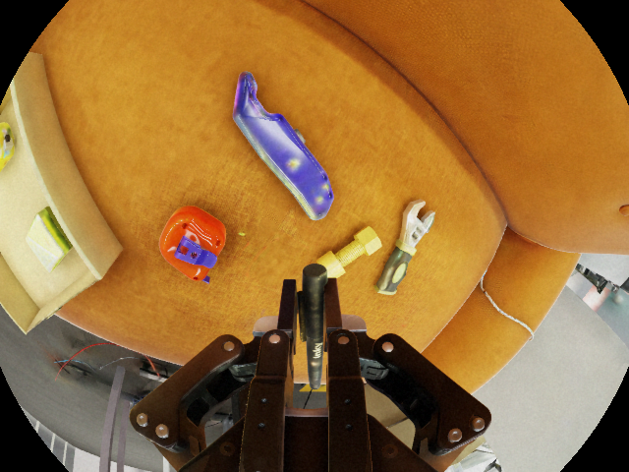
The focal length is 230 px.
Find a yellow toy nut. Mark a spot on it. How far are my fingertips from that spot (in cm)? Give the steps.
Where the fingertips would meet: at (311, 292), depth ≈ 13.3 cm
Yellow toy nut: at (368, 240), depth ≈ 23.0 cm
Forward = object depth - fingertip depth = 23.0 - 13.3 = 9.7 cm
Right of the fingertips ≈ 5.5 cm
Down from the fingertips ≈ -2.8 cm
Straight-line distance = sqrt(forward^2 + right^2 + down^2) = sqrt(9.7^2 + 5.5^2 + (-2.8)^2) = 11.5 cm
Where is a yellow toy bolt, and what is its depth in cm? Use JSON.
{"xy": [347, 256], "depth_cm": 23.5}
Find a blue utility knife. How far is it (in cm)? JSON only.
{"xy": [276, 146], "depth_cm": 17.1}
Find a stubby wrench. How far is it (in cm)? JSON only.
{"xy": [397, 261], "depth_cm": 26.5}
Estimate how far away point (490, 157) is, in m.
0.223
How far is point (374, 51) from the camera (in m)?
0.178
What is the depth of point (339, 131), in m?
0.200
